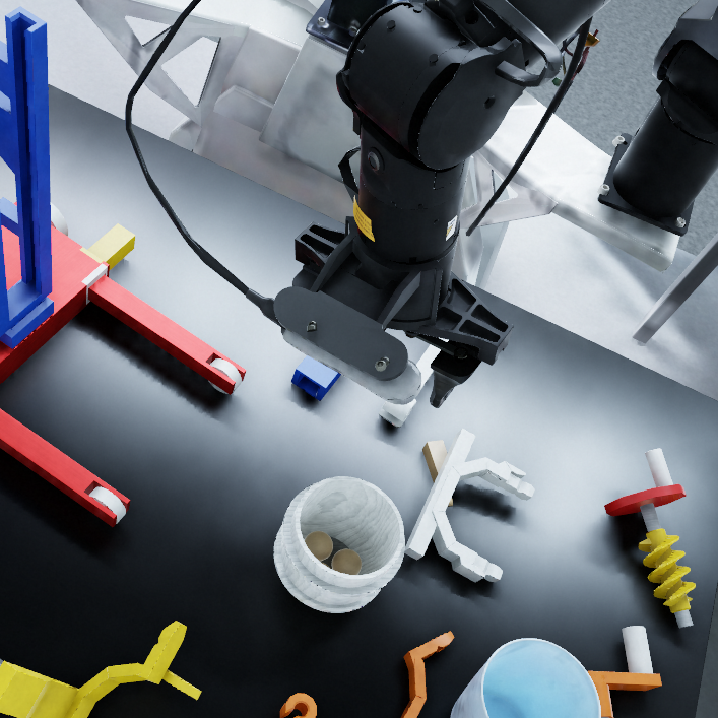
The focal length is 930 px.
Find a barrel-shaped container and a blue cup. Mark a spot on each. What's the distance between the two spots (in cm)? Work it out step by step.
Barrel-shaped container: at (376, 533), depth ≈ 63.7 cm
Blue cup: at (514, 715), depth ≈ 62.7 cm
Difference across the image ≈ 15.3 cm
Depth difference = 63.7 − 62.7 = 1.0 cm
Distance = √(difference across the image² + depth difference²) = √(15.3² + 1.0²) = 15.3 cm
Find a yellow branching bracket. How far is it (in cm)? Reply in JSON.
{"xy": [15, 694], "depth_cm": 51.4}
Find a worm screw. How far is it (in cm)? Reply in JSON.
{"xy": [635, 505], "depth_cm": 69.5}
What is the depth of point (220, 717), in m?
0.590
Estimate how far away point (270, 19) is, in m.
0.982
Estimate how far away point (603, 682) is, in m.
0.631
